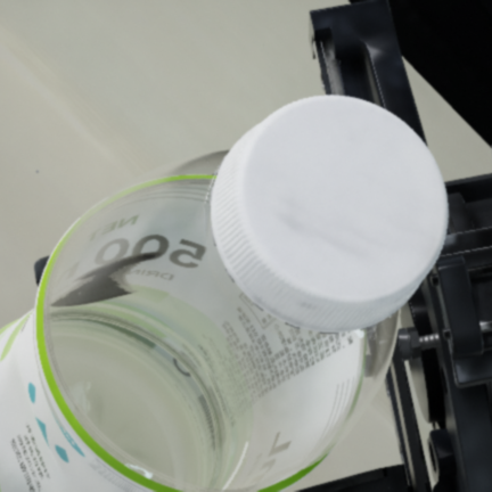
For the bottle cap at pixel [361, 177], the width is 4.1 centimeters.
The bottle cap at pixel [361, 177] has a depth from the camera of 41.1 centimeters.
